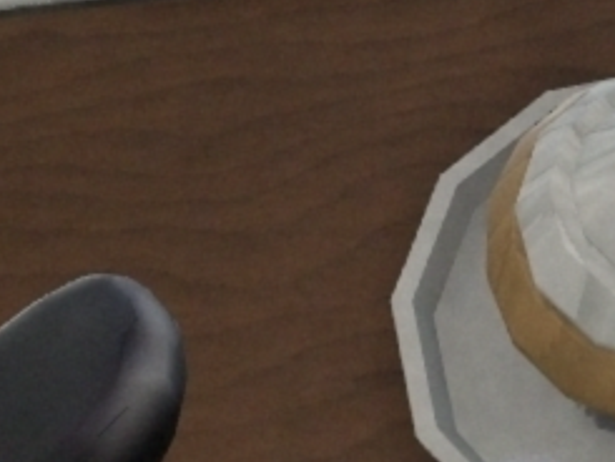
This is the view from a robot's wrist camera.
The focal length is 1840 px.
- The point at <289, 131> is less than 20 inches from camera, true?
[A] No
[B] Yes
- [B] Yes
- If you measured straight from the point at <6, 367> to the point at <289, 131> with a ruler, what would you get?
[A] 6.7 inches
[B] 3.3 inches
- [A] 6.7 inches
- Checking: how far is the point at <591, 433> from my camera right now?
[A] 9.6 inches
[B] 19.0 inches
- [A] 9.6 inches
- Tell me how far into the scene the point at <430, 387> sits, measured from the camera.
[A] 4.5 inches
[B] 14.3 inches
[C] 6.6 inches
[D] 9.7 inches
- [D] 9.7 inches
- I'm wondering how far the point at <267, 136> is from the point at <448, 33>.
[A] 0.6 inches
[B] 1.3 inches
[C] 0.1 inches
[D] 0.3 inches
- [B] 1.3 inches
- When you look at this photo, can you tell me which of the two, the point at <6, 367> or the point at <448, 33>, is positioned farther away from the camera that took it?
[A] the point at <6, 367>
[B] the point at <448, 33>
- [B] the point at <448, 33>
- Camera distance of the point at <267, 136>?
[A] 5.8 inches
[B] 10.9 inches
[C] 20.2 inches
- [B] 10.9 inches
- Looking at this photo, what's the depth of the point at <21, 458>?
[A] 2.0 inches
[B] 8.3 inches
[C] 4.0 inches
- [C] 4.0 inches
